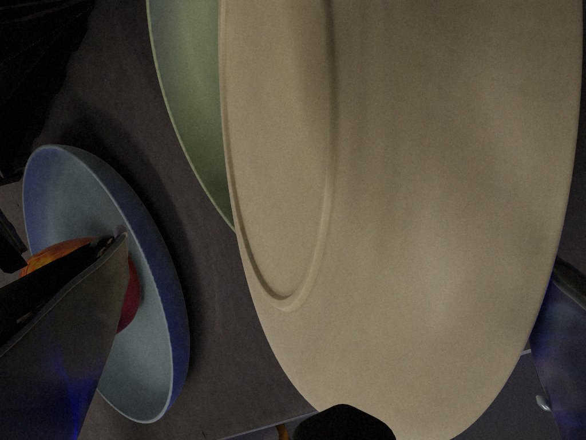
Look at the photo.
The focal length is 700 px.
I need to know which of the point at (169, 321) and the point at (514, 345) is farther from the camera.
the point at (169, 321)
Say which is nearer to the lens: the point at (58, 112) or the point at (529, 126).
the point at (529, 126)
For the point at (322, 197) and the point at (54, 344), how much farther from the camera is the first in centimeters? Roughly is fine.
4 centimetres
